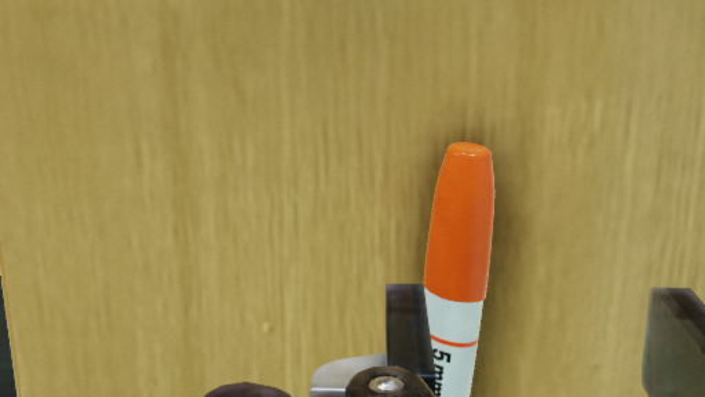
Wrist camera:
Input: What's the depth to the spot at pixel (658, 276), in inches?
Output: Around 11.5 in
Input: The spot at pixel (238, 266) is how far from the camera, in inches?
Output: Around 11.7 in
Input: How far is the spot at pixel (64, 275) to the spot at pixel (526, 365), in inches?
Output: Around 6.7 in
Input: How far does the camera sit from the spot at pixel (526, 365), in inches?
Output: Around 12.0 in
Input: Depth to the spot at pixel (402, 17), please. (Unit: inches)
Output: Around 10.6 in
